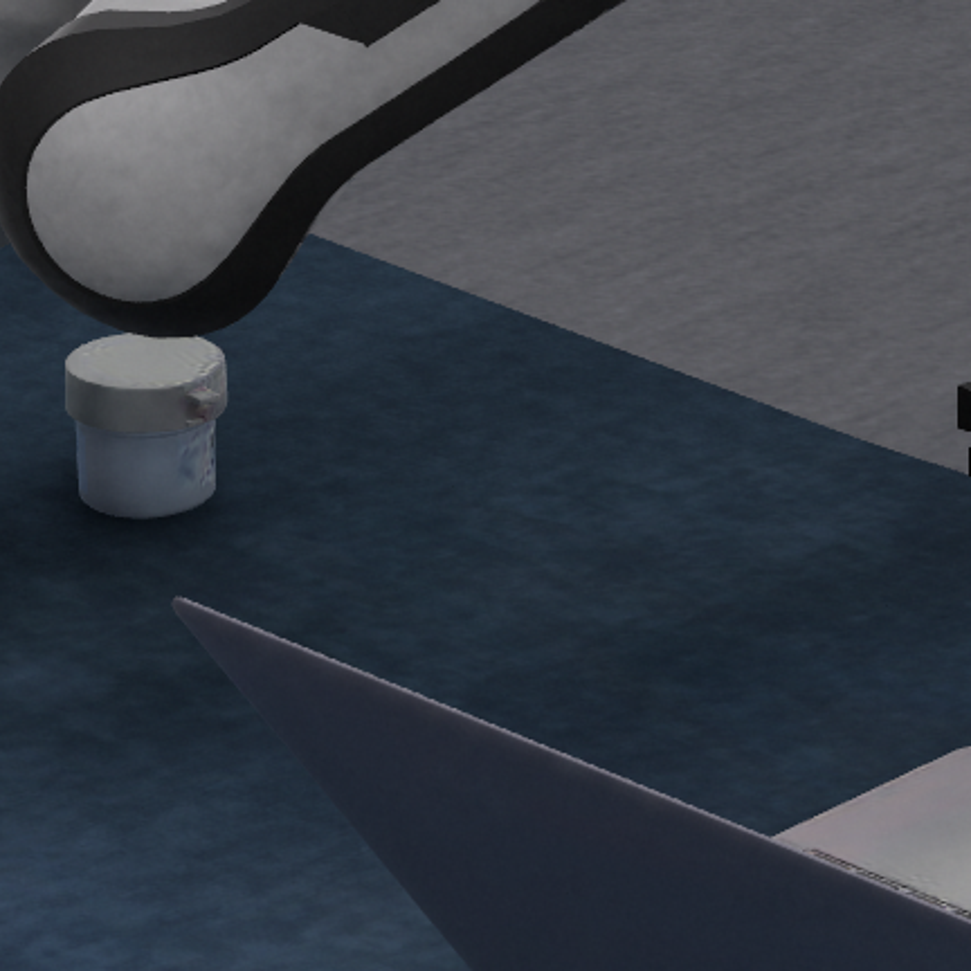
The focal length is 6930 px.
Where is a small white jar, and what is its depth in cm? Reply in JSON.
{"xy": [174, 484], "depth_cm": 237.0}
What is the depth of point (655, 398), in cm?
245.5
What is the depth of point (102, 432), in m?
2.37
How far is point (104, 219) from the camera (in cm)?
203.1
